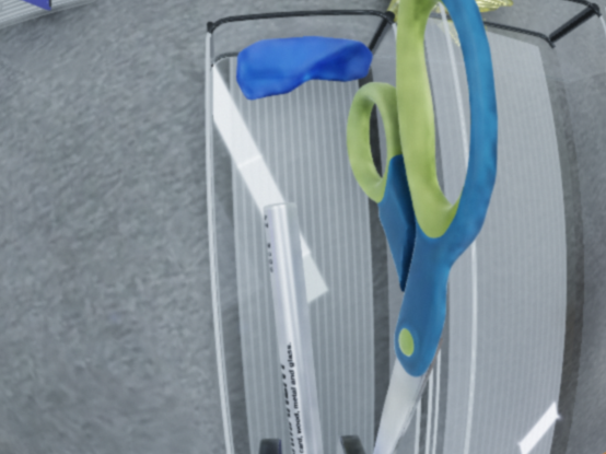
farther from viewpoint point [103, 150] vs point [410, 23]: point [103, 150]
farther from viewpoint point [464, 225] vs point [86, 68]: point [86, 68]
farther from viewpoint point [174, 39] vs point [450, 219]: point [174, 39]
